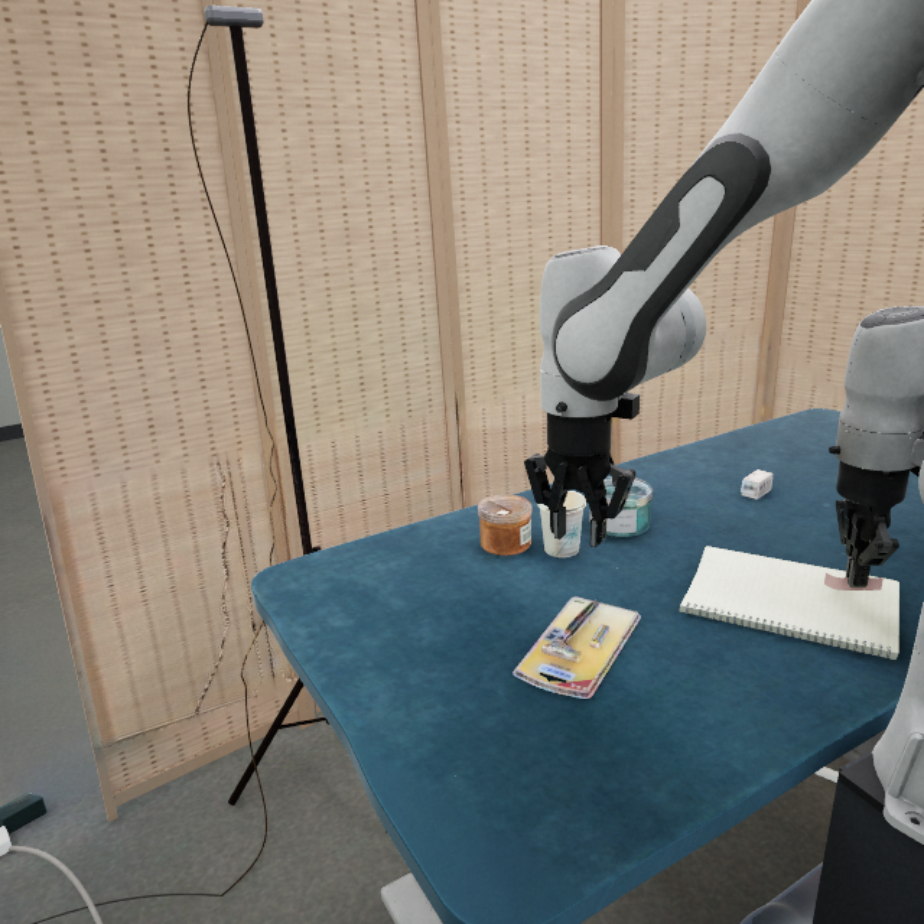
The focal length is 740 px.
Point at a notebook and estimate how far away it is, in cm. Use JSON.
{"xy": [764, 591], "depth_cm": 100.3}
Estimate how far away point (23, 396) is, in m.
1.290
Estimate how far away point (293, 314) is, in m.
1.531
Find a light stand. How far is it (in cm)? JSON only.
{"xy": [236, 15], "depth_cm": 116.1}
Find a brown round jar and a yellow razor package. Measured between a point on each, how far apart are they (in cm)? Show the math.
Brown round jar: pixel (490, 533), depth ≈ 114.3 cm
Yellow razor package: pixel (582, 663), depth ≈ 88.1 cm
Difference in the image plane ≈ 16.4 cm
Depth difference = 114.3 - 88.1 = 26.2 cm
Distance = √(difference in the image plane² + depth difference²) = √(16.4² + 26.2²) = 30.9 cm
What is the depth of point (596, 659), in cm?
88.8
